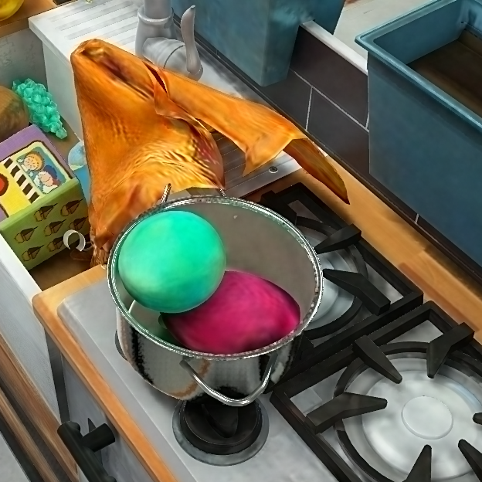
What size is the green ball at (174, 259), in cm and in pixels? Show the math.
Physical span ≈ 6.3 cm
Opposite edges: (135, 299), (210, 224)
Span in pixels = √((210 - 135)² + (299 - 224)²) = 106 px
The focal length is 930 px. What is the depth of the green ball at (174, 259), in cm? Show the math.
Depth = focal length × physical span / span in pixels = 930 × 6.3 / 106 = 55.3 cm
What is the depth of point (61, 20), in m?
0.916
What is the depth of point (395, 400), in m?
0.579
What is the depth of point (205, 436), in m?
0.559
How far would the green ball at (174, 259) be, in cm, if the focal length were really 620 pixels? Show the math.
Depth = focal length × physical span / span in pixels = 620 × 6.3 / 106 = 36.8 cm
